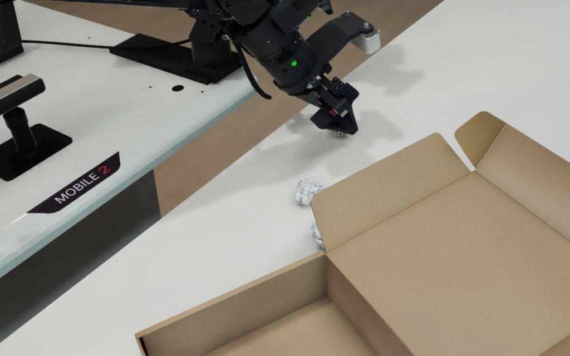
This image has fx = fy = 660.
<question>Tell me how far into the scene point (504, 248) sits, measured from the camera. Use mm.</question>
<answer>578</answer>
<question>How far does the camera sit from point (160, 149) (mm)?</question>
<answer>907</answer>
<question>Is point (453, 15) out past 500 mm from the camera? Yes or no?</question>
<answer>yes</answer>
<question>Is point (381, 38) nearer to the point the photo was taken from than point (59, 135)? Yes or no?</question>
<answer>no</answer>
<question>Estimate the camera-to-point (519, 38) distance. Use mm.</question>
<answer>1047</answer>
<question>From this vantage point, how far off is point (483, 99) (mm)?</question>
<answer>915</answer>
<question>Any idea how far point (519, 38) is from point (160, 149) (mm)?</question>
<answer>590</answer>
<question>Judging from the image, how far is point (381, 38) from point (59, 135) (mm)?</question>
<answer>2001</answer>
